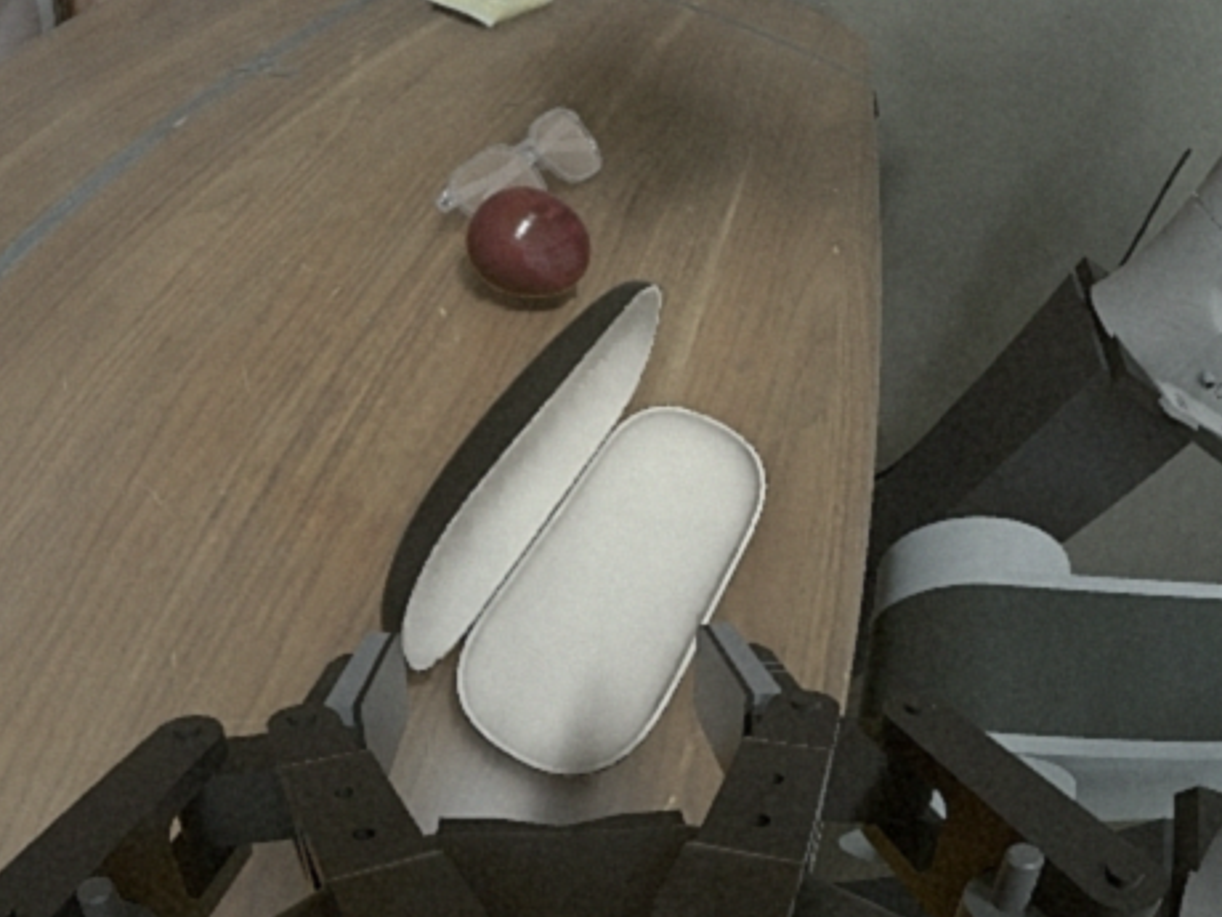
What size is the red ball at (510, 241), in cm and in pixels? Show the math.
True size ≈ 5.7 cm
Edges: (465, 241), (589, 241)
Apparent size = 589 - 465 = 124 px
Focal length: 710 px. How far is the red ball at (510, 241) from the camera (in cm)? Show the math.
Depth = focal length × true size / apparent size = 710 × 5.7 / 124 = 32.6 cm
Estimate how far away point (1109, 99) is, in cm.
69.1
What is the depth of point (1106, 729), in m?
0.425
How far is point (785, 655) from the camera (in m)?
0.268
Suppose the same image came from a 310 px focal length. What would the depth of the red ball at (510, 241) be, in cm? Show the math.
Depth = focal length × true size / apparent size = 310 × 5.7 / 124 = 14.2 cm
